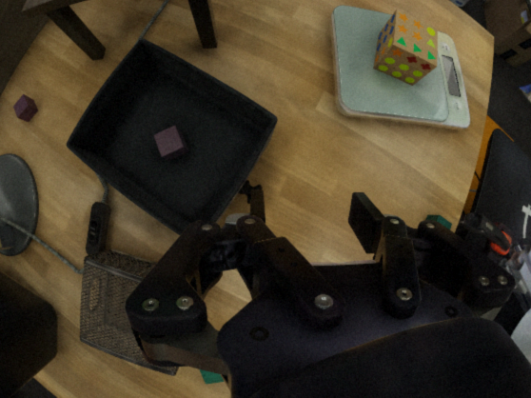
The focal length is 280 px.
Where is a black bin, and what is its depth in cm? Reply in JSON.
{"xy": [123, 119], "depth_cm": 29.2}
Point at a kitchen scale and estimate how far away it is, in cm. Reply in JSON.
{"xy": [436, 109], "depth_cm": 28.5}
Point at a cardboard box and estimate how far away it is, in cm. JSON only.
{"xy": [517, 7], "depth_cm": 85.8}
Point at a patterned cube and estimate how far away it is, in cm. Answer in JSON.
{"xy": [407, 41], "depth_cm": 23.6}
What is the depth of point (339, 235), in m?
0.29
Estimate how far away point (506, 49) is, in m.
1.05
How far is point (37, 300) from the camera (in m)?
0.25
